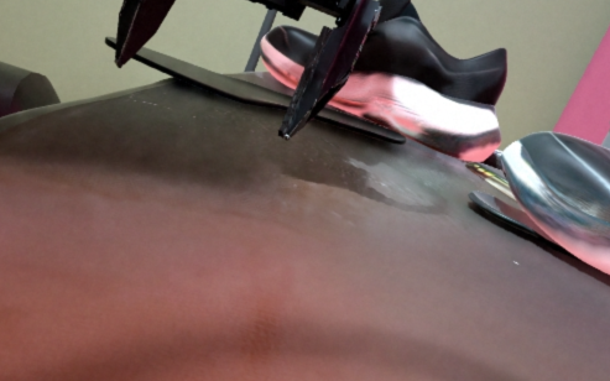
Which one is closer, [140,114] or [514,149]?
[140,114]

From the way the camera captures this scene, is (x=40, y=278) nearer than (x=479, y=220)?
Yes

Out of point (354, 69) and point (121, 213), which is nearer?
point (121, 213)

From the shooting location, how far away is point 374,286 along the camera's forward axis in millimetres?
165

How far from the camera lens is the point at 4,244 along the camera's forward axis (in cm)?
10.6

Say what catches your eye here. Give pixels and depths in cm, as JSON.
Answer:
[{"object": "black sneaker", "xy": [553, 179], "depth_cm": 31.5}, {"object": "black shoe insole", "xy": [239, 87], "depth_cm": 41.6}]

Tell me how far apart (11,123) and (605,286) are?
294mm

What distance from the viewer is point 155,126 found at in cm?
23.2

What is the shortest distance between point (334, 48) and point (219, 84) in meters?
0.168

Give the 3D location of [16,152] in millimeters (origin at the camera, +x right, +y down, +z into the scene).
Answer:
(-83, -11, 149)

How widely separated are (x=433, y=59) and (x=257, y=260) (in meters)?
0.460

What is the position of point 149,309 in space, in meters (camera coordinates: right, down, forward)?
(-0.031, 0.024, 0.106)

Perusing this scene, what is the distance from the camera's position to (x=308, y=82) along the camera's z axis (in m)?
0.230

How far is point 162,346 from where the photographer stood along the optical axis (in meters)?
0.098

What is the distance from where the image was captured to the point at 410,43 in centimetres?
55.7

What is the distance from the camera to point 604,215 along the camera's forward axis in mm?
296

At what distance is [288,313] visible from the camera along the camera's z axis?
0.421 ft

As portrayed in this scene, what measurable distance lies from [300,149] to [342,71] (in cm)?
8.1
